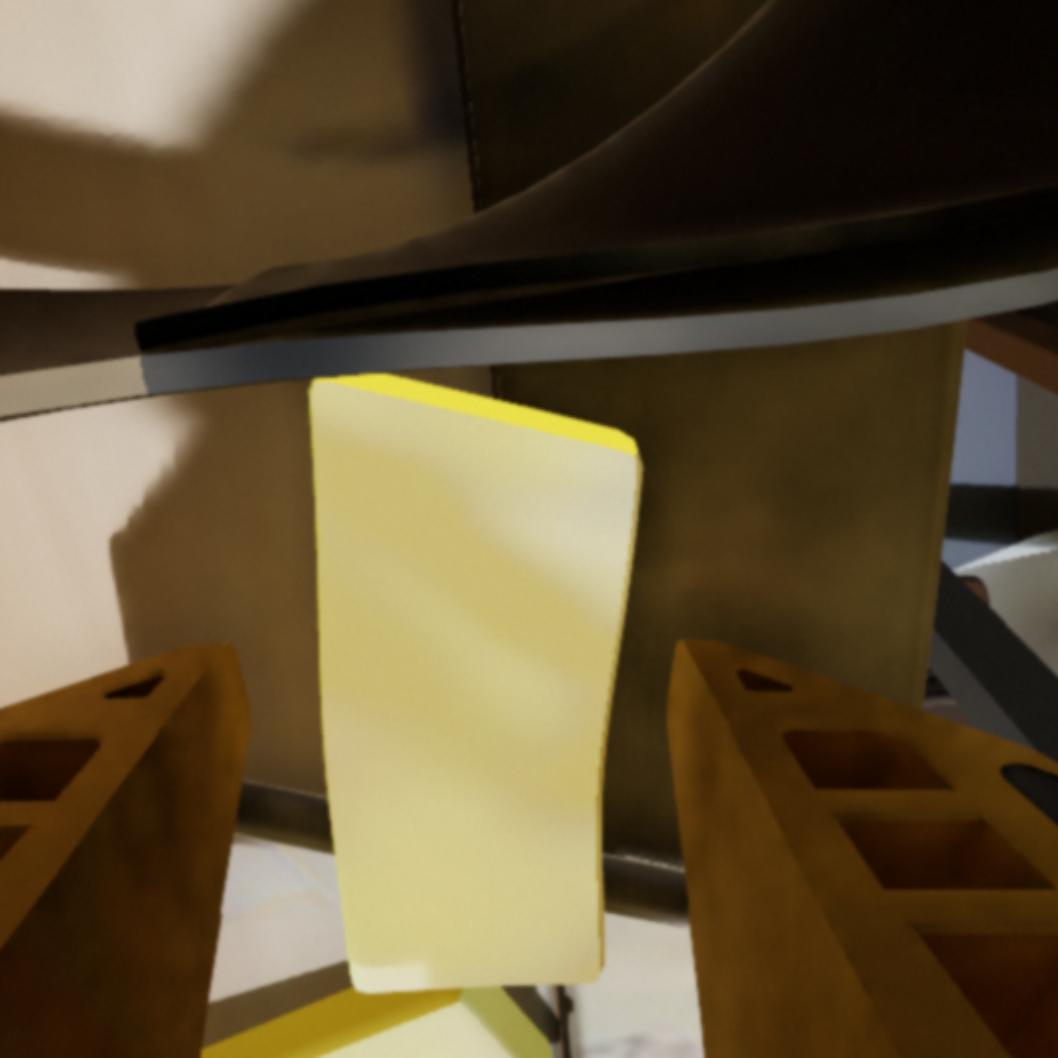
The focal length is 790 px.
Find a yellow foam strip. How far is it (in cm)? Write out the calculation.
Location: (488, 709)
Edge pixels: (321, 685), (616, 674)
Size in pixels = √((616 - 321)² + (685 - 674)²) = 295 px
Actual size ≈ 3.1 cm
Depth = focal length · actual size / size in pixels = 790 · 3.1 / 295 = 8.3 cm
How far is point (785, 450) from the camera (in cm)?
9.0
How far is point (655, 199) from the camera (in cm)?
4.4
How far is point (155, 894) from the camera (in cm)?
6.8
